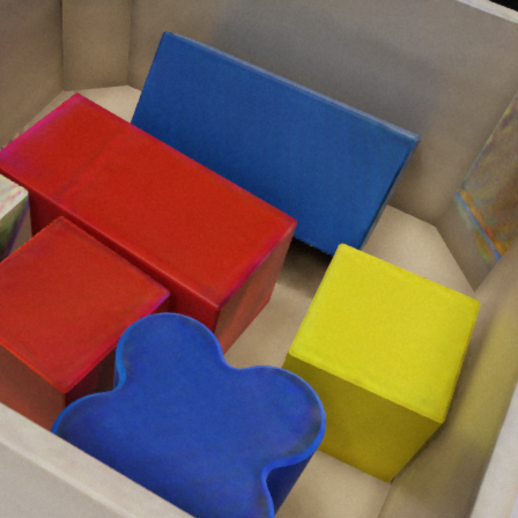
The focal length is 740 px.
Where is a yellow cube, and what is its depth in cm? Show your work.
Position in the image: (412, 340)
Opposite edges: (335, 458), (414, 274)
Size in the image = √((414 - 335)² + (458 - 274)²) = 200 px
Physical size ≈ 3.9 cm
Depth = focal length × physical size / size in the image = 740 × 3.9 / 200 = 14.4 cm
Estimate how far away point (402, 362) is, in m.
0.133
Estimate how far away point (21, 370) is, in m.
0.132
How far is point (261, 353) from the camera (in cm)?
16.5
